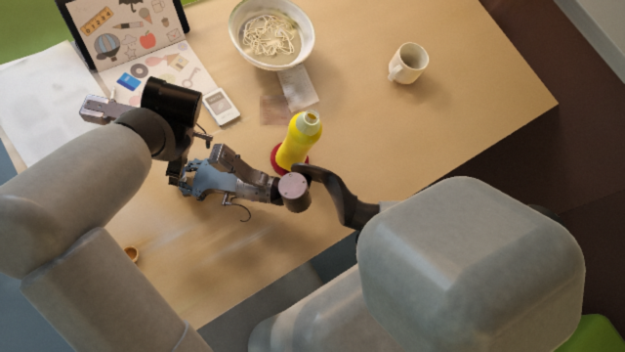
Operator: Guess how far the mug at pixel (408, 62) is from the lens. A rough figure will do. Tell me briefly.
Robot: Somewhere near 124cm.
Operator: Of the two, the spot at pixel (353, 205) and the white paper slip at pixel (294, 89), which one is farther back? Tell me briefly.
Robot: The white paper slip at pixel (294, 89) is the more distant one.
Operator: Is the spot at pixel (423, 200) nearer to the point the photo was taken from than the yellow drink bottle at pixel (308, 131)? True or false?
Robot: True.
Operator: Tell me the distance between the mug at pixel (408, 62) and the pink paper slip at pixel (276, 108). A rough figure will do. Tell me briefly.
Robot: About 41cm.
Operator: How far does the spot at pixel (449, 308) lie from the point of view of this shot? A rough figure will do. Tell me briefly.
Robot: Estimated at 30cm.
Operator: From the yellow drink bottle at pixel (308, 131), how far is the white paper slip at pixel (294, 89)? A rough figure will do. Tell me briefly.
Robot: ~29cm
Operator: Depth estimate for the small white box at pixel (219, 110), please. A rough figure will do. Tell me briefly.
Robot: 105cm from the camera.
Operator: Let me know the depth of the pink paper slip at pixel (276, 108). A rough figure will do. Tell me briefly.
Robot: The pink paper slip at pixel (276, 108) sits about 110cm away.
